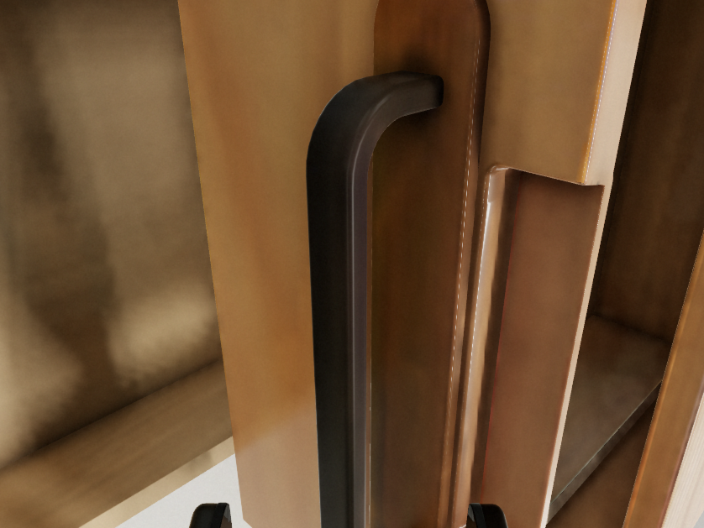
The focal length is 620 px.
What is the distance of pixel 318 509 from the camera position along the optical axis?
252mm

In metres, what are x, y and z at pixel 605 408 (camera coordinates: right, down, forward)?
(0.147, 0.084, 0.357)

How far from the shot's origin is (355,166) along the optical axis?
0.126 meters

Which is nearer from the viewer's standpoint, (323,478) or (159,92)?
(323,478)

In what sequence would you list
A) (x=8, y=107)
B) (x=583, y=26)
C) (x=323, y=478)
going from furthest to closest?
(x=8, y=107) → (x=323, y=478) → (x=583, y=26)

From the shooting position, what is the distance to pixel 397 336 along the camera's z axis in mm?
176

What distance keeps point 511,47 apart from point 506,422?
10.3 cm

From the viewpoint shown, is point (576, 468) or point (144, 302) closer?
point (576, 468)

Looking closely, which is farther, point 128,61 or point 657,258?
point 657,258

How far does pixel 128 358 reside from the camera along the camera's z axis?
35.5 cm

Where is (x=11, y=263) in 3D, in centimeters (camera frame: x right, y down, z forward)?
(-16.0, 0.0, 29.2)

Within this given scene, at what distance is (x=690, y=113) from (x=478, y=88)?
29.3 cm

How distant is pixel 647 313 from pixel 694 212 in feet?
0.255

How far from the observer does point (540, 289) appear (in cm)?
15.5

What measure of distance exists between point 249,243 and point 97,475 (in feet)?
0.567

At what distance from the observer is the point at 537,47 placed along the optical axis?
125mm

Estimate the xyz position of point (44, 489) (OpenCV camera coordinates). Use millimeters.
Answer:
(-152, 112, 305)

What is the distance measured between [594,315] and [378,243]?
333mm

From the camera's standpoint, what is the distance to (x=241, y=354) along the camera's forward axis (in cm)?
25.5

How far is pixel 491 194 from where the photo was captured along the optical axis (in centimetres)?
14.6

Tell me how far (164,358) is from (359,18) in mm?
273

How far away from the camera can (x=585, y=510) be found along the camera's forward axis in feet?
1.050

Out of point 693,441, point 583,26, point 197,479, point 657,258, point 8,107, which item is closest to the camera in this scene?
point 583,26
